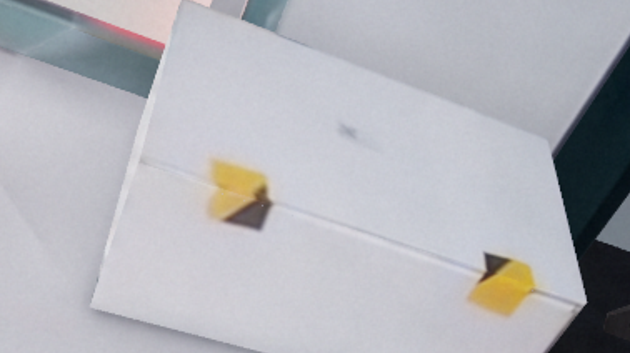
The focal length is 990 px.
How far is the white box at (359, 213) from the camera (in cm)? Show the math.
Actual size ≈ 33.8 cm
Edge pixels: (131, 151), (579, 273)
Apparent size = √((579 − 131)² + (273 − 151)²) = 464 px
Distance from the camera = focal length × actual size ÷ apparent size = 990 × 33.8 ÷ 464 = 72.1 cm
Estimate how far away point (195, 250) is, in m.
0.678
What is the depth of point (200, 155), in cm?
66.0
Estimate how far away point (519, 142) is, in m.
0.867
